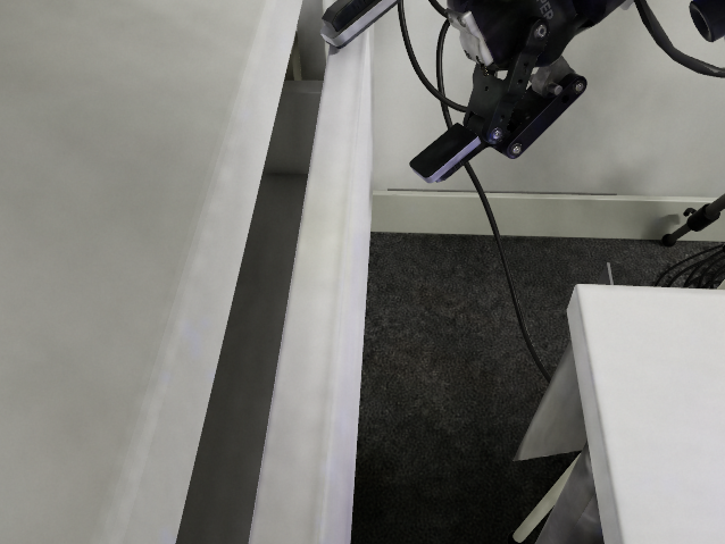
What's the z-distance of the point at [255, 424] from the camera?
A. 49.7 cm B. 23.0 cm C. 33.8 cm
C.
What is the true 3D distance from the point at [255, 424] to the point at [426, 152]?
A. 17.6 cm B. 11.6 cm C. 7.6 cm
A.
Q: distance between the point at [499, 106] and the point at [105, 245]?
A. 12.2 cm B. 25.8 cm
B.
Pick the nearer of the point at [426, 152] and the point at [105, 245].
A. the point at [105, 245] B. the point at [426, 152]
A.
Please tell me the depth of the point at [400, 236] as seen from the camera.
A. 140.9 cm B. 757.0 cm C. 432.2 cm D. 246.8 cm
A.
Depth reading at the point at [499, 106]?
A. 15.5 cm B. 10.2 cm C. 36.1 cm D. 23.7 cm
C.
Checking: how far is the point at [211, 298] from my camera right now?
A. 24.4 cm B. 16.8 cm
B.
